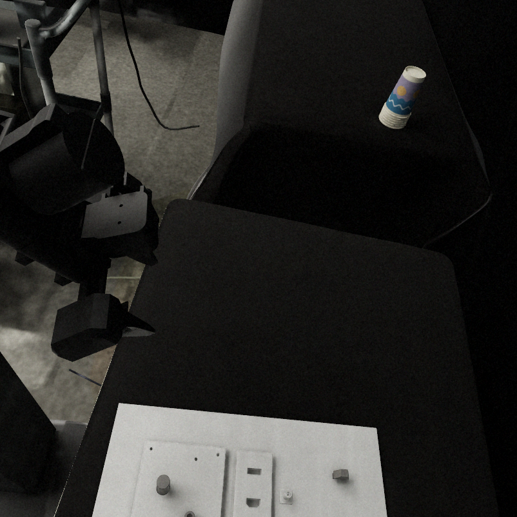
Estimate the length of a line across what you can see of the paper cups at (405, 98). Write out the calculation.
Physical size ≈ 6.4 cm
Edges: (391, 91), (414, 103)
Apparent size = √((414 − 391)² + (103 − 91)²) = 26 px
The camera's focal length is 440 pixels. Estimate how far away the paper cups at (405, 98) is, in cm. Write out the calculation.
Depth = focal length × physical size ÷ apparent size = 440 × 6.4 ÷ 26 = 108.3 cm
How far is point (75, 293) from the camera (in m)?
1.602
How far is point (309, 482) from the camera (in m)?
0.600
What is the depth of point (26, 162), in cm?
30.2
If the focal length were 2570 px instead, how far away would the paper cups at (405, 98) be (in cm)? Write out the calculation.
Depth = focal length × physical size ÷ apparent size = 2570 × 6.4 ÷ 26 = 632.6 cm
